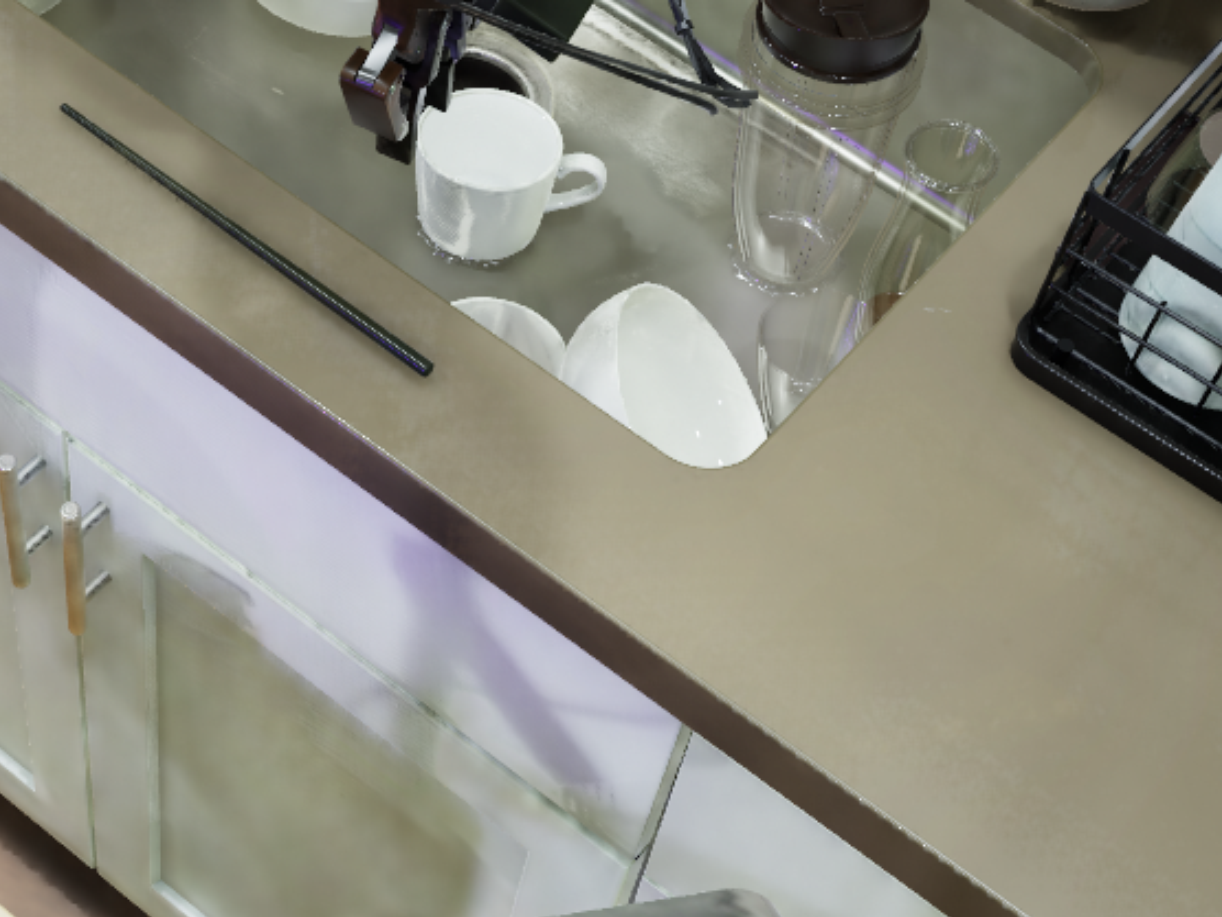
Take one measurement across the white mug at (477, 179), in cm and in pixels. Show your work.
True size ≈ 10.8 cm
Edge pixels: (417, 230), (552, 118)
Apparent size = √((552 − 417)² + (230 − 118)²) = 175 px
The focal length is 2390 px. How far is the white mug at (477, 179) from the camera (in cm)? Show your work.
Distance from the camera = focal length × true size / apparent size = 2390 × 10.8 / 175 = 147.5 cm
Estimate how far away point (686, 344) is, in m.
1.37
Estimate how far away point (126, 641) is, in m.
1.53
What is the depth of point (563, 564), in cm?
112.6
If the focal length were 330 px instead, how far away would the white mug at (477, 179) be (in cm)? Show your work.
Distance from the camera = focal length × true size / apparent size = 330 × 10.8 / 175 = 20.4 cm
